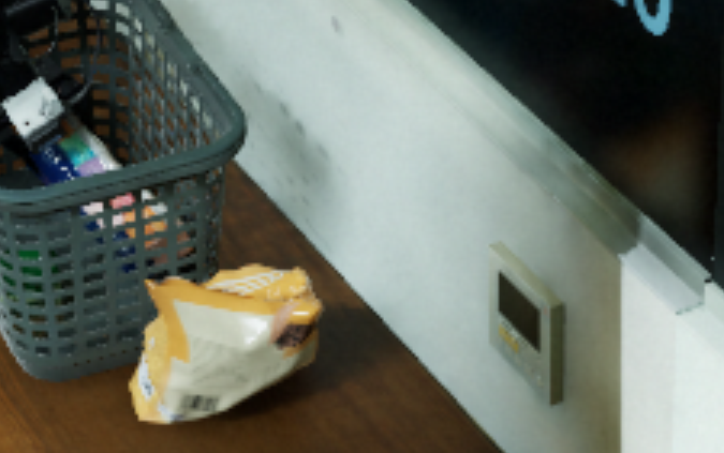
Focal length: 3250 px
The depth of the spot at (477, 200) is 11 feet.
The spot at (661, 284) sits 10 feet from the camera.
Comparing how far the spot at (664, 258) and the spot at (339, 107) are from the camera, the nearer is the spot at (664, 258).
